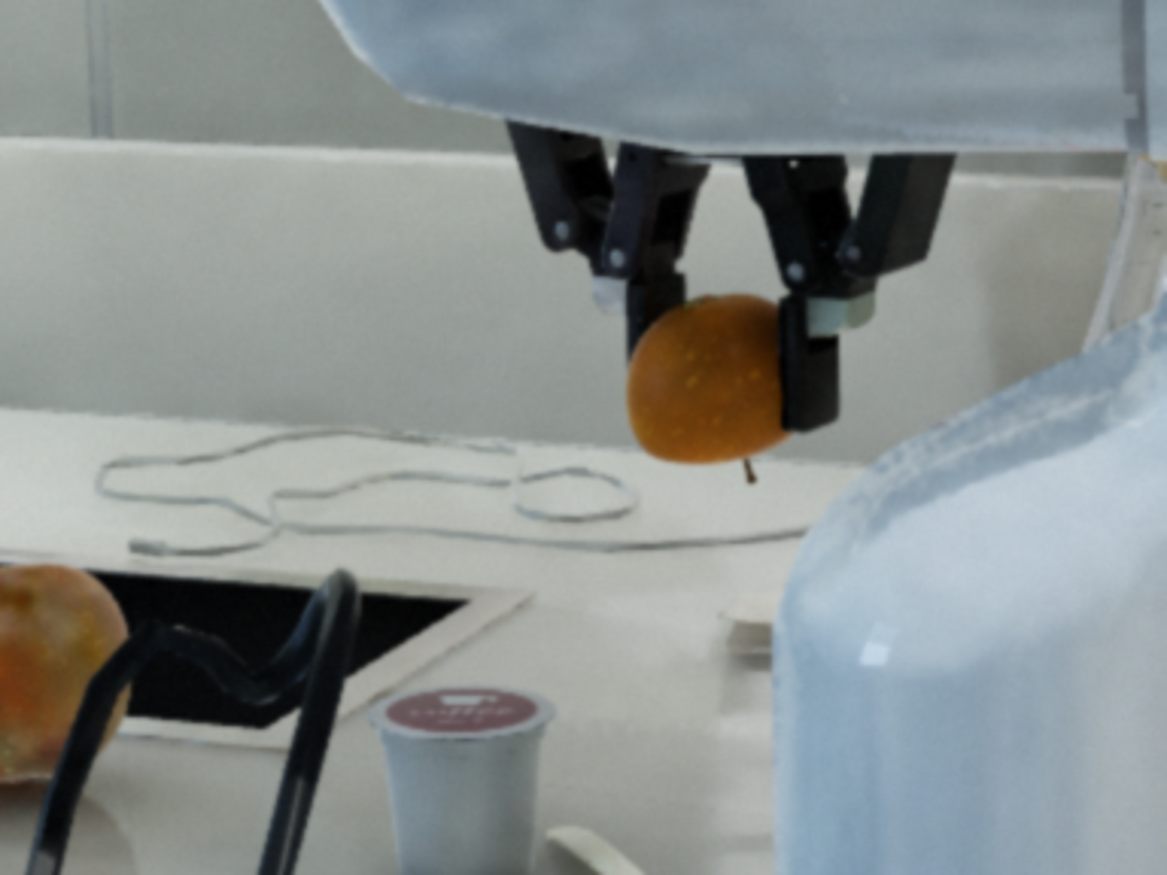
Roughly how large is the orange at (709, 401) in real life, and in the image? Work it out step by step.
Real size ≈ 4.6 cm
Edges: (709, 294), (709, 464)
Apparent size = 464 - 294 = 170 px
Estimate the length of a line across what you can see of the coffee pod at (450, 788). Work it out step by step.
Real size ≈ 4.0 cm
Edges: (389, 788), (537, 788)
Apparent size = 537 - 389 = 148 px
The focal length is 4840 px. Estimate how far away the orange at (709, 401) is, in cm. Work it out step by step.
Depth = focal length * real size / apparent size = 4840 * 4.6 / 170 = 131.0 cm
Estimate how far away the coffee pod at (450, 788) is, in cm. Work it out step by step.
Depth = focal length * real size / apparent size = 4840 * 4.0 / 148 = 130.8 cm
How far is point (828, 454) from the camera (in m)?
1.734
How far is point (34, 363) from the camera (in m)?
1.873
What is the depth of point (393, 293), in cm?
179.7
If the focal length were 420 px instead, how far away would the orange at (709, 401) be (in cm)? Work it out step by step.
Depth = focal length * real size / apparent size = 420 * 4.6 / 170 = 11.4 cm
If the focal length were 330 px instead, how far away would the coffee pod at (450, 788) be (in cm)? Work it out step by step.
Depth = focal length * real size / apparent size = 330 * 4.0 / 148 = 8.9 cm
